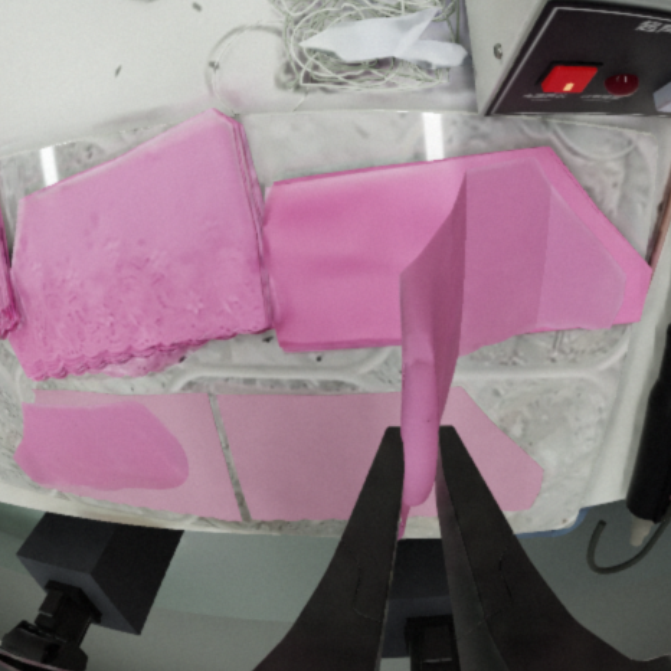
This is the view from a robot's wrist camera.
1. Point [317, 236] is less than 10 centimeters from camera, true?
No
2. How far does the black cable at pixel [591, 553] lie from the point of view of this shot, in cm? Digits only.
32.9
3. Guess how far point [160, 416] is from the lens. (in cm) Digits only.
29.9
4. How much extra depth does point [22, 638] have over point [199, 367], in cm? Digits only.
8.2
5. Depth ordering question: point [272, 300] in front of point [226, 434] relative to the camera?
Yes
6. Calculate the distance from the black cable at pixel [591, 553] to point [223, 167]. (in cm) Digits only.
41.5
